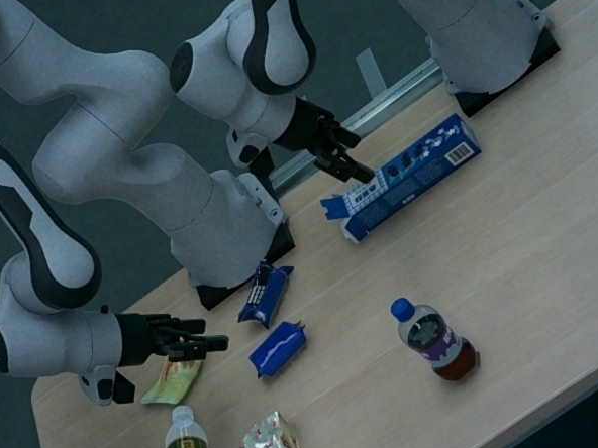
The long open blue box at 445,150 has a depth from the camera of 3.8 metres.
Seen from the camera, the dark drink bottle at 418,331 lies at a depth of 3.5 metres.
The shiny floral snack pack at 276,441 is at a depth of 3.7 metres.
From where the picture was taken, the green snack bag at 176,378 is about 3.9 metres away.
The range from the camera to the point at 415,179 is 3.8 metres.
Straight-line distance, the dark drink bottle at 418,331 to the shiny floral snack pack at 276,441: 0.3 metres.
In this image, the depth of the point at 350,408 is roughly 3.7 metres.
